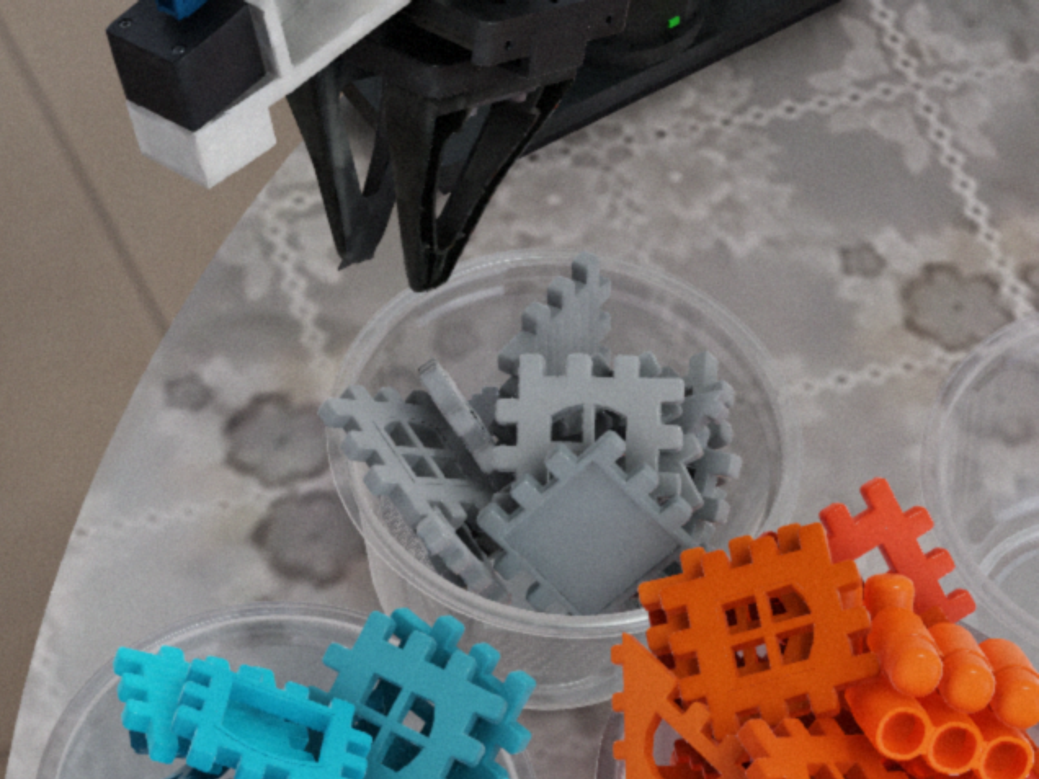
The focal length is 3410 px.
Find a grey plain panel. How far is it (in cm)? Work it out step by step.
Location: (572, 554)
Edges: (532, 583), (656, 472)
Apparent span = sqrt((656 - 532)^2 + (583 - 472)^2) = 166 px
Physical span ≈ 5.0 cm
Distance from the camera = focal length * physical span / apparent span = 3410 * 5.0 / 166 = 102.7 cm
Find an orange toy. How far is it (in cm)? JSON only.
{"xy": [925, 658], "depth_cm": 91.1}
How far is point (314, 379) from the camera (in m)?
1.135
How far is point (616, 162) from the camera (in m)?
1.185
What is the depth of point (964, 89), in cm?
120.5
